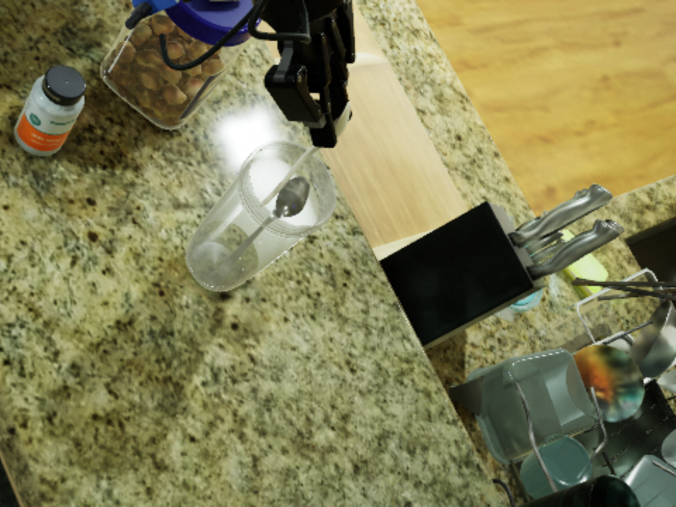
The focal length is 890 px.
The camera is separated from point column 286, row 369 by 100 centimeters.
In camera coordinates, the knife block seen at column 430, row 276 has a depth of 116 centimeters.
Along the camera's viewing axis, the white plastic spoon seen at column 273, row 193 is 87 centimeters out.
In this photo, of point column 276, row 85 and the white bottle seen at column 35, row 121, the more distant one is the white bottle seen at column 35, row 121.
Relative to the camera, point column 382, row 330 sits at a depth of 109 centimeters.
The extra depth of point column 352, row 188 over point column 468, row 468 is 23 centimeters.
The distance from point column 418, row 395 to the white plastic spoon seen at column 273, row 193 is 35 centimeters.
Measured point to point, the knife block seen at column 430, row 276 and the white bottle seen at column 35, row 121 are 51 centimeters apart.
